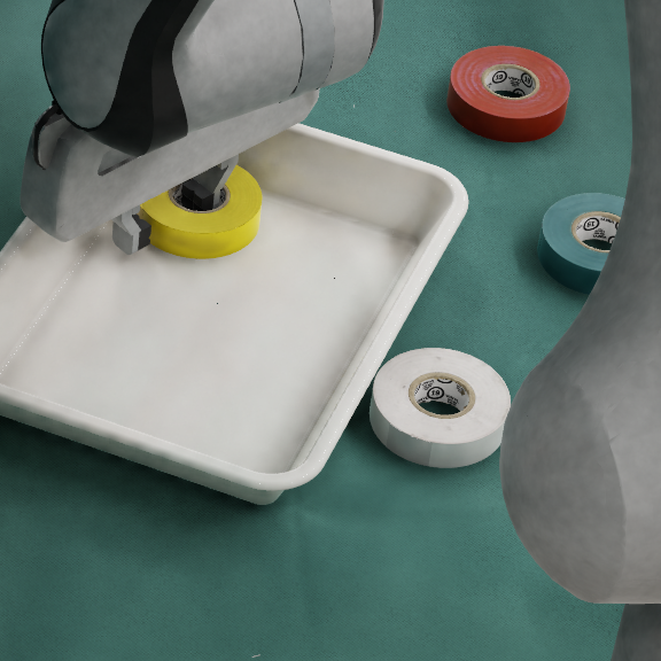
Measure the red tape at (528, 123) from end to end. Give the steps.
True span ≈ 7.4 cm
Endpoints: (448, 84), (566, 103)
Span in pixels = √((566 − 448)² + (103 − 84)²) = 120 px
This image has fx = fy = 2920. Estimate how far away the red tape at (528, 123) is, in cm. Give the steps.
Distance = focal length × true span / span in pixels = 2920 × 7.4 / 120 = 180.1 cm
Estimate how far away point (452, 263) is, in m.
1.729
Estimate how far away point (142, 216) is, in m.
1.722
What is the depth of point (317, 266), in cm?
171.7
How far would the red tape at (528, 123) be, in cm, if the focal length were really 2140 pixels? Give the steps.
Distance = focal length × true span / span in pixels = 2140 × 7.4 / 120 = 132.0 cm
